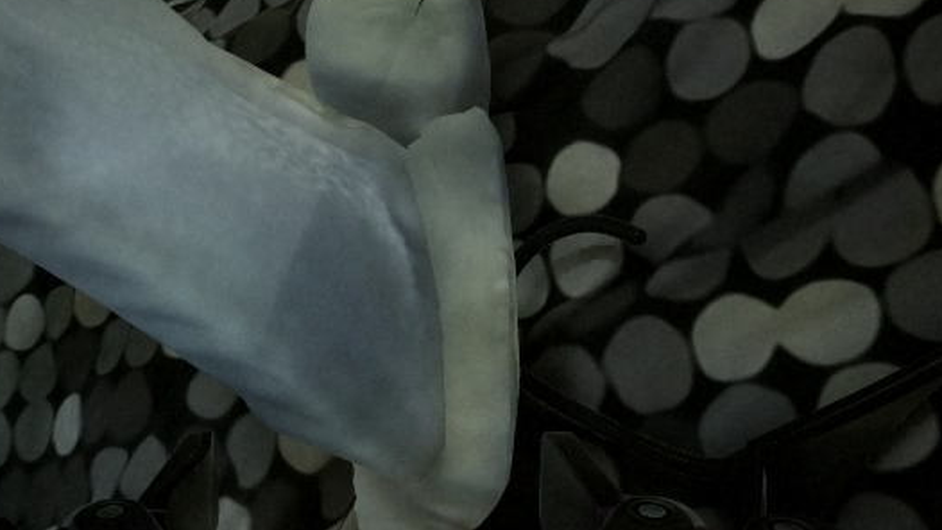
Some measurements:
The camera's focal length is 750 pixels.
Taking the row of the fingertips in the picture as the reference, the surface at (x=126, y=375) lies above it.
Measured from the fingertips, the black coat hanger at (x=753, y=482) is 0.100 m away.
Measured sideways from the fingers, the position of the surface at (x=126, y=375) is 0.120 m to the left.
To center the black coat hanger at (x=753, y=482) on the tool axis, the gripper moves 0.097 m to the right and 0.015 m down.
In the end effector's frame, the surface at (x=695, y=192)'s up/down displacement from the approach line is 0.059 m up.
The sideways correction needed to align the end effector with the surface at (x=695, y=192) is 0.105 m to the right.
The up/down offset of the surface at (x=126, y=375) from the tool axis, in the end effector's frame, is 0.032 m down.
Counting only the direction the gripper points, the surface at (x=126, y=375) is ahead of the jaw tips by 0.185 m.
